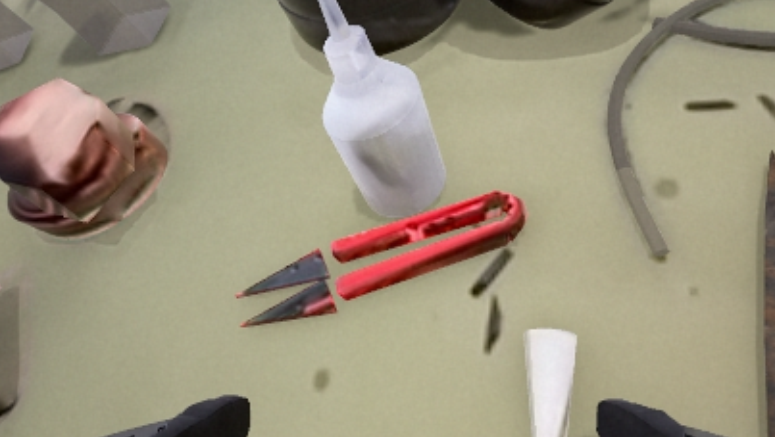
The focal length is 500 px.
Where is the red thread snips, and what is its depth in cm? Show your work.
Location: (450, 247)
Edge pixels: (419, 213), (438, 269)
Size in the image = sqrt((438 - 419)**2 + (269 - 213)**2) = 59 px
True size ~ 2.3 cm
Depth = focal length * true size / size in the image = 500 * 2.3 / 59 = 19.5 cm
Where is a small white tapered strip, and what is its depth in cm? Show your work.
Location: (547, 401)
Edge pixels: (529, 393), (571, 393)
Size in the image = 571 - 529 = 42 px
True size ~ 1.2 cm
Depth = focal length * true size / size in the image = 500 * 1.2 / 42 = 14.3 cm
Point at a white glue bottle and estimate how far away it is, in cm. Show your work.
Location: (404, 141)
Edge pixels: (342, 158), (429, 117)
Size in the image = sqrt((429 - 342)**2 + (158 - 117)**2) = 96 px
True size ~ 3.3 cm
Depth = focal length * true size / size in the image = 500 * 3.3 / 96 = 17.2 cm
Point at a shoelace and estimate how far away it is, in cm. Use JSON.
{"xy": [710, 0], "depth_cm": 21.2}
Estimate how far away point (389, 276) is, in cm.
18.2
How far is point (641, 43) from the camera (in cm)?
20.9
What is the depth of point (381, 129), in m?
0.161
